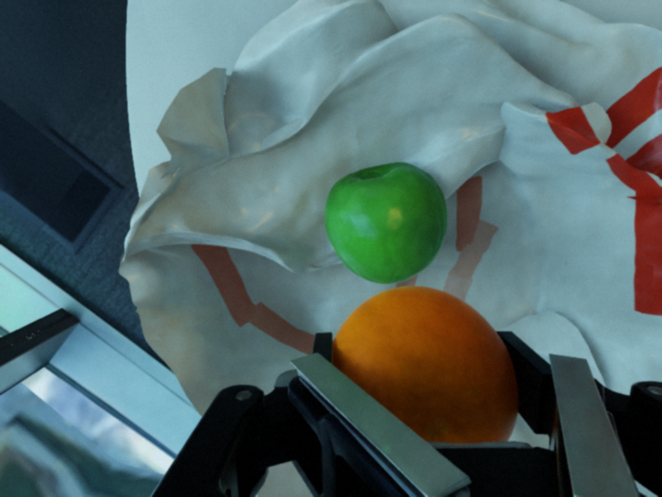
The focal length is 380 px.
[INFO] the green apple at pixel (390,205) depth: 21.3 centimetres
[INFO] point-to-point distance the green apple at pixel (390,205)–pixel (455,332): 9.7 centimetres
[INFO] estimated 3D distance, pixel (615,347) to pixel (462,372): 19.7 centimetres
[INFO] pixel (462,372) camera depth: 12.5 centimetres
[INFO] straight-line distance pixel (204,308) to pixel (65,314): 110.9 centimetres
[INFO] distance from pixel (431,124) to pixel (613,252): 14.2 centimetres
[INFO] sensor-to-pixel (65,314) distance: 111.6 centimetres
